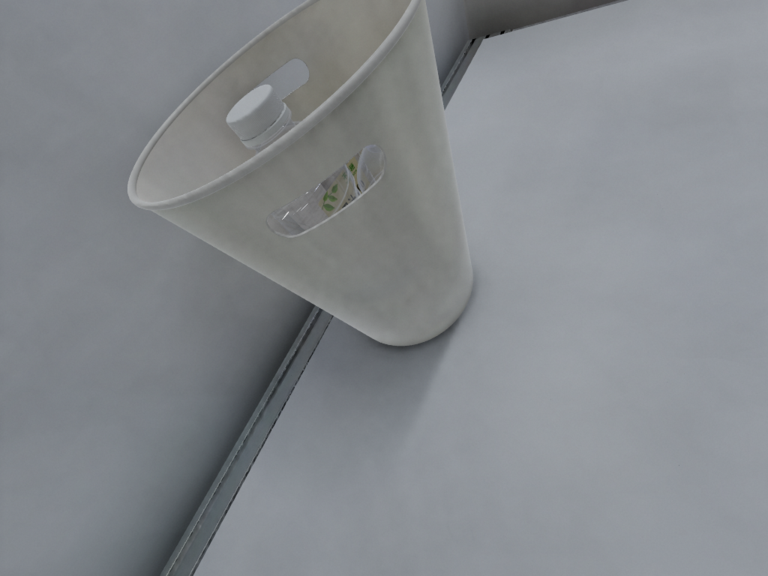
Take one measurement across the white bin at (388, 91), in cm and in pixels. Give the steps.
Real size ≈ 15.1 cm
Edge pixels: (274, 281), (426, 10)
Apparent size = sqrt((426 - 274)^2 + (281 - 10)^2) = 311 px
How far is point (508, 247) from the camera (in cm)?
31.7
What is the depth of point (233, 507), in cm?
30.5
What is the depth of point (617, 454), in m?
0.20
